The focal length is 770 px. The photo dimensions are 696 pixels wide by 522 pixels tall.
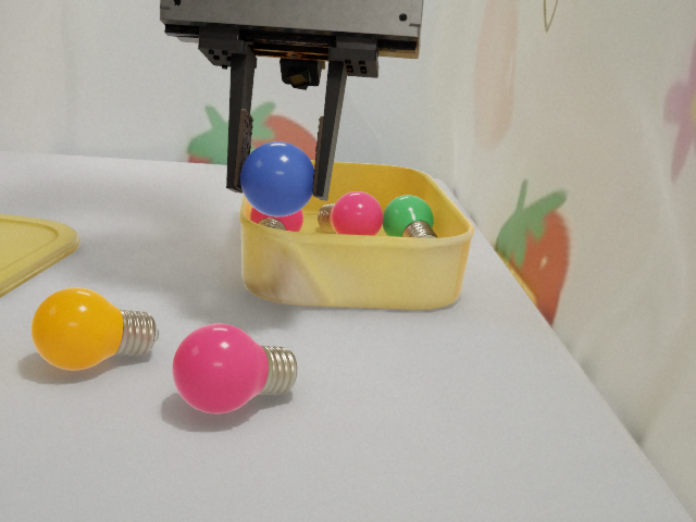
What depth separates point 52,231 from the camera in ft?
1.999

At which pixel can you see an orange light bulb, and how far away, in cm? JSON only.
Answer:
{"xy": [96, 334], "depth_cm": 39.0}

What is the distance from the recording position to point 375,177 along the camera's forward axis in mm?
723

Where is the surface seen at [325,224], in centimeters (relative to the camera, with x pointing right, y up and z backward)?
(-1.9, 3.1, -66.3)

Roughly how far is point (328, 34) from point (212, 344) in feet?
0.626

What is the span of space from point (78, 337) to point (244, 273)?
0.160m

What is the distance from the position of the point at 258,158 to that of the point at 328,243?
8.9cm

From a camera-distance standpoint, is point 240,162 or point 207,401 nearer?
point 207,401

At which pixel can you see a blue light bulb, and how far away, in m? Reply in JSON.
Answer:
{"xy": [277, 171], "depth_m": 0.426}

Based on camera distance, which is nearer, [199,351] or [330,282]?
[199,351]

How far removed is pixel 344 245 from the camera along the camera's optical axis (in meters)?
0.498

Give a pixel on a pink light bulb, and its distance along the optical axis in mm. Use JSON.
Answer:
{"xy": [231, 378], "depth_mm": 355}

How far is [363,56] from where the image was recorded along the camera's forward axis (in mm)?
430

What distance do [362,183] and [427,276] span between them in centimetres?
23.1

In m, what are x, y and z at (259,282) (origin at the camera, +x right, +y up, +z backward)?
(-0.059, -0.014, -0.515)

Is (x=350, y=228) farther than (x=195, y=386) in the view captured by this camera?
Yes

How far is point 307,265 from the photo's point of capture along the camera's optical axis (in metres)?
0.501

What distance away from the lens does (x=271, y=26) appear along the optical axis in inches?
16.97

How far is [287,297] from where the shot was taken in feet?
1.672

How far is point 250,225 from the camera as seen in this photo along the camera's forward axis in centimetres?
50.5
